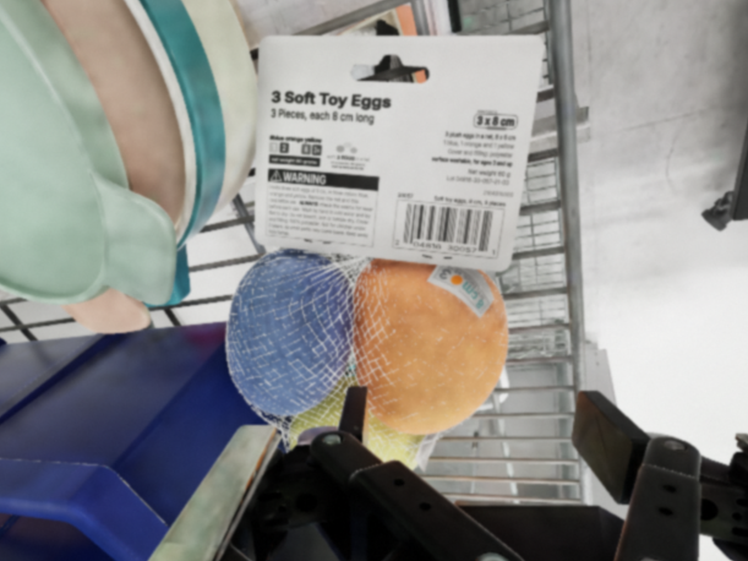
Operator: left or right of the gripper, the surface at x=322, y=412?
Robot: Left.
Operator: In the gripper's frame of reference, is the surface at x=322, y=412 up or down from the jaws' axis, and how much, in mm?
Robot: Down by 26 mm.
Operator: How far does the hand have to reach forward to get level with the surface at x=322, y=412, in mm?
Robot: 47 mm.
